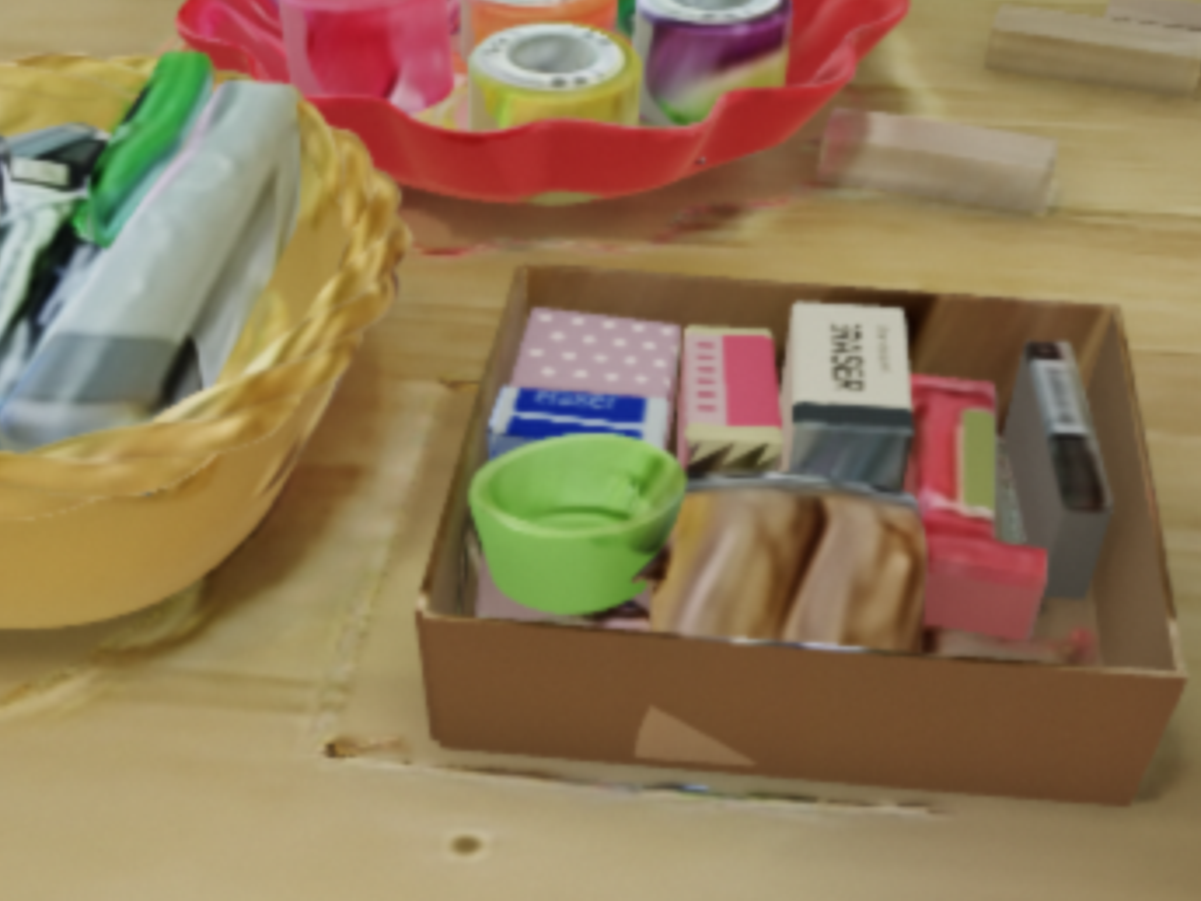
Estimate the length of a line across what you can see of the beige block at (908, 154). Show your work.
Actual size ≈ 6.6 cm
Edges: (821, 142), (1053, 175)
Size in pixels = sqrt((1053 - 821)^2 + (175 - 142)^2) = 234 px
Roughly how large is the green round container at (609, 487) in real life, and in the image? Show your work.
Actual size ≈ 4.2 cm
Edges: (482, 547), (683, 496)
Size in pixels = sqrt((683 - 482)^2 + (547 - 496)^2) = 207 px
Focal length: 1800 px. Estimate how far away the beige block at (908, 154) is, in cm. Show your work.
Depth = focal length * actual size / size in pixels = 1800 * 6.6 / 234 = 50.8 cm
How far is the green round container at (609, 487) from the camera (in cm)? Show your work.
Depth = focal length * actual size / size in pixels = 1800 * 4.2 / 207 = 36.5 cm
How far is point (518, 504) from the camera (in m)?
0.377
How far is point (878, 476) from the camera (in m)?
0.388
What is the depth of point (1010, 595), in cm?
37.0
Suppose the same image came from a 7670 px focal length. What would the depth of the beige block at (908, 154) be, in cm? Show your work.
Depth = focal length * actual size / size in pixels = 7670 * 6.6 / 234 = 216.3 cm
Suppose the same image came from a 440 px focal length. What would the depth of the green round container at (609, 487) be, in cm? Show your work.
Depth = focal length * actual size / size in pixels = 440 * 4.2 / 207 = 8.9 cm
